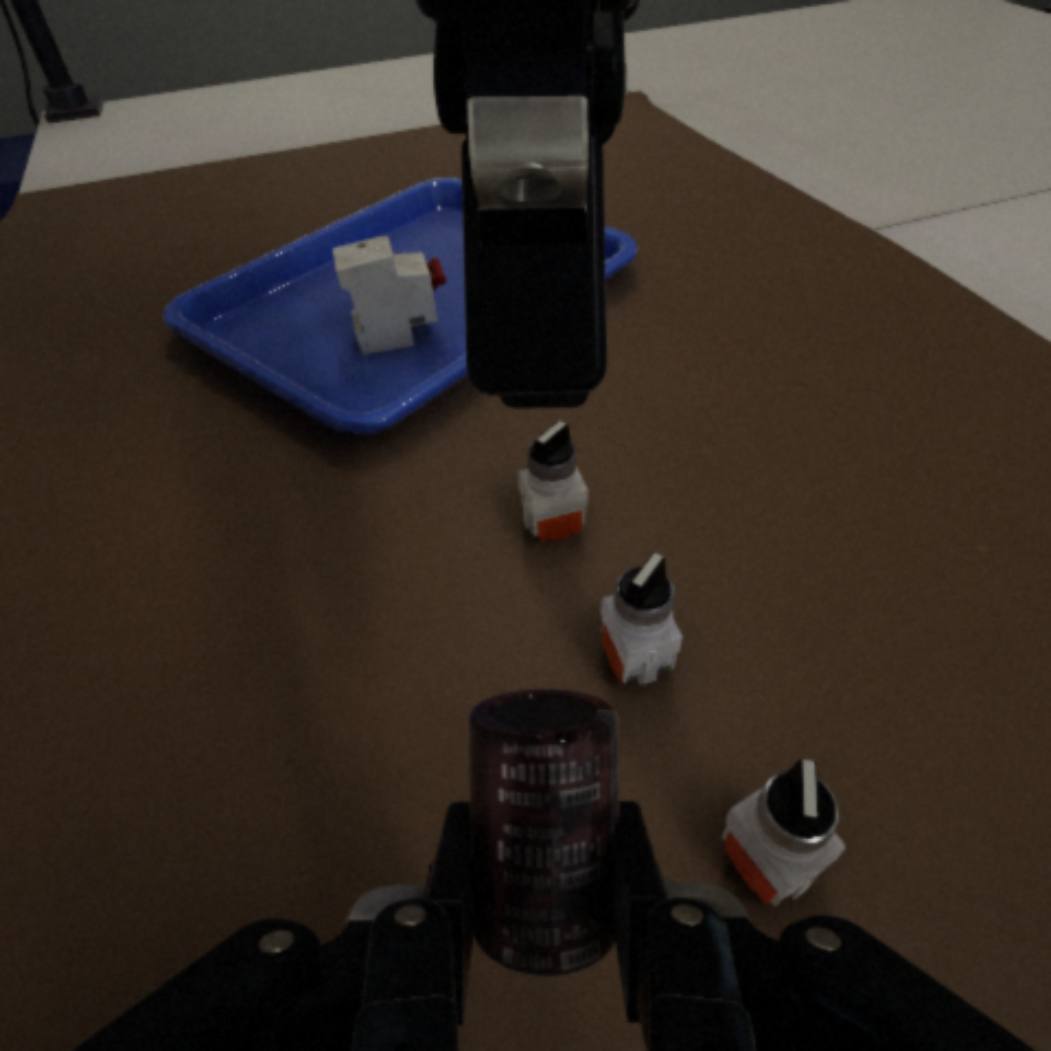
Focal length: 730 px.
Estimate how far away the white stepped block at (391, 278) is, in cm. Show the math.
Actual size ≈ 8.2 cm
Endpoints: (381, 236), (408, 345)
Apparent size = √((408 − 381)² + (345 − 236)²) = 112 px
Distance = focal length × actual size / apparent size = 730 × 8.2 / 112 = 53.4 cm
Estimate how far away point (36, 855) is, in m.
0.320
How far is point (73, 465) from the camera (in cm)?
49.9
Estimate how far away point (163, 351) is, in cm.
59.2
